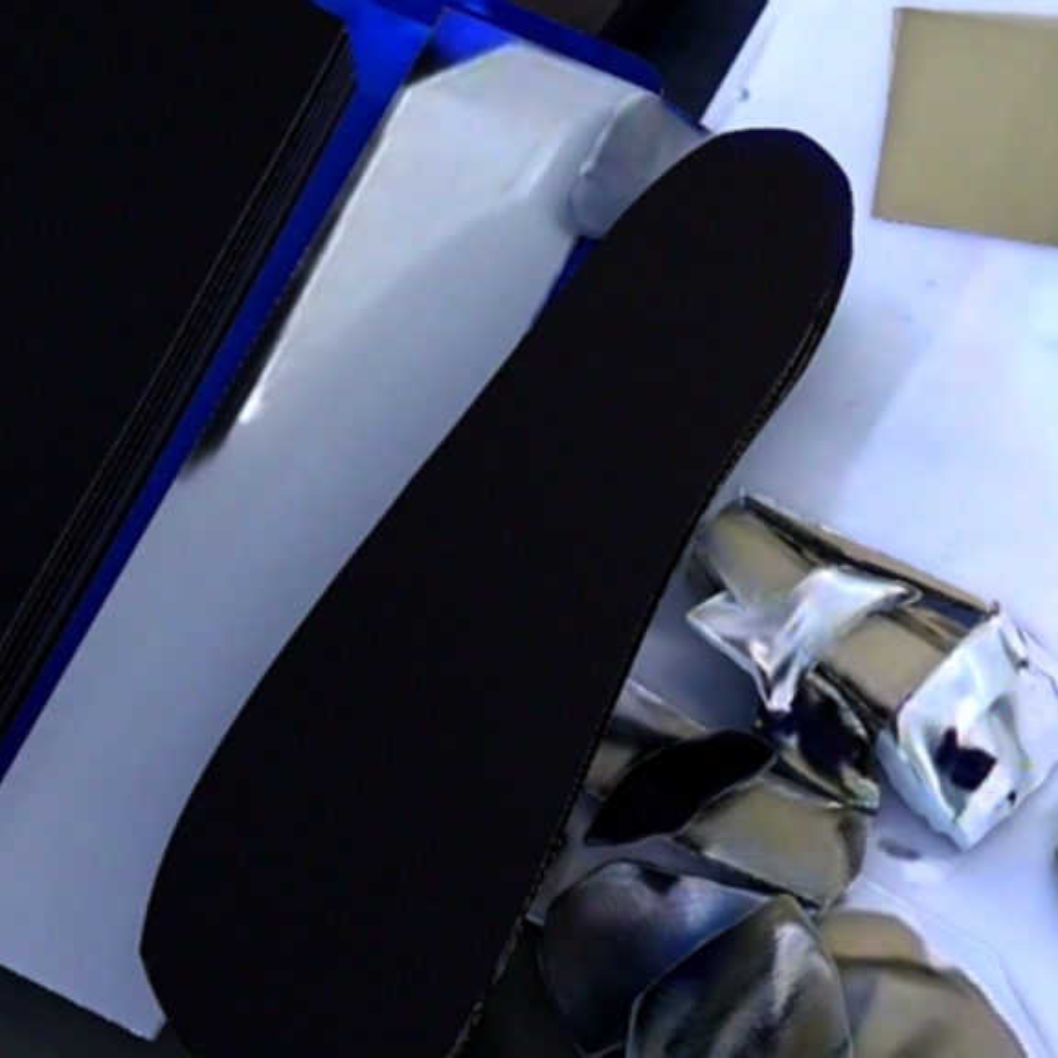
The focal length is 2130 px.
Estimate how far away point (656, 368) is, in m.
1.45
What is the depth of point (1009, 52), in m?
1.71
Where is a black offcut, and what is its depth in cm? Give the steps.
Pixel: (720, 765)
Edge pixels: (587, 847), (749, 732)
Apparent span = √((749 - 587)² + (847 - 732)²) = 199 px
Physical span ≈ 13.7 cm
Depth = focal length × physical span / apparent span = 2130 × 13.7 / 199 = 146.6 cm
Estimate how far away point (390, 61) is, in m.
1.76
